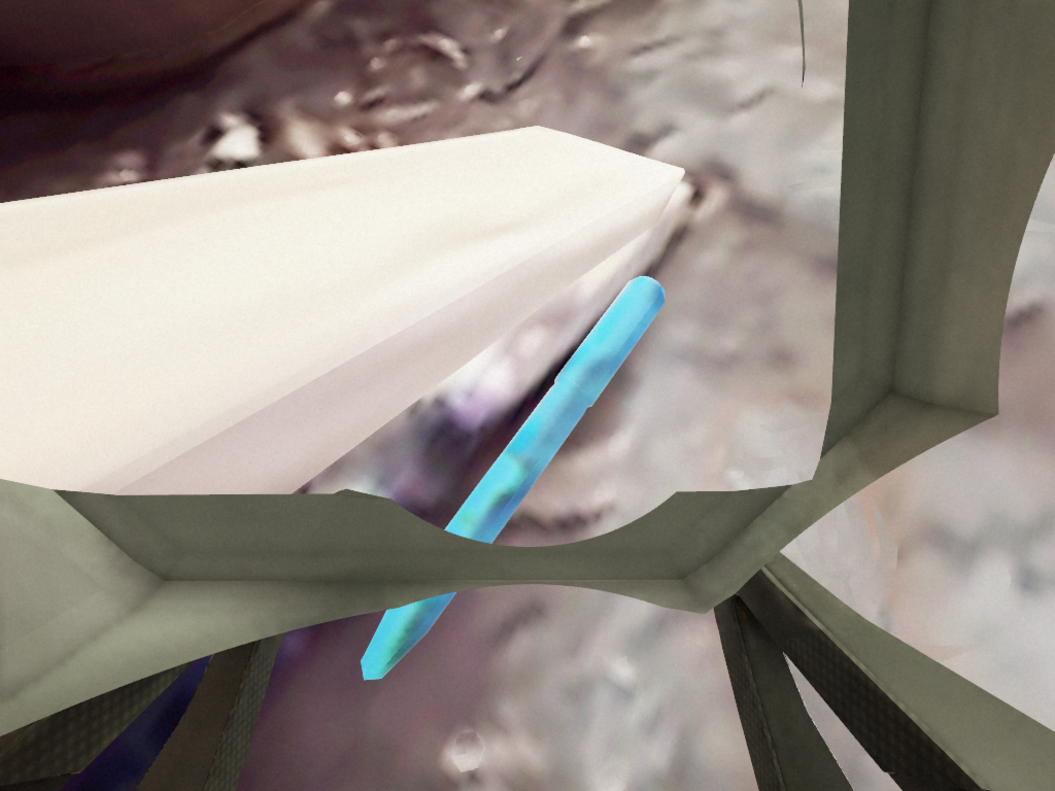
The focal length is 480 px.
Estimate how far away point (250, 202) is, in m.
0.090
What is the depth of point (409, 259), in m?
0.077
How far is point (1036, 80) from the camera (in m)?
0.012
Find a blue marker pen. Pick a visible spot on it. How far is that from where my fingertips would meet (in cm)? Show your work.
Where the fingertips would meet: pixel (503, 539), depth ≈ 10.7 cm
Blue marker pen: pixel (523, 463), depth ≈ 11.7 cm
Ahead = object depth - fingertip depth = 11.7 - 10.7 = 1.0 cm
Right of the fingertips ≈ 0.4 cm
Down from the fingertips ≈ -1.5 cm
Total distance = √(ahead² + right² + down²) = √(1.0² + 0.4² + (-1.5)²) = 1.8 cm
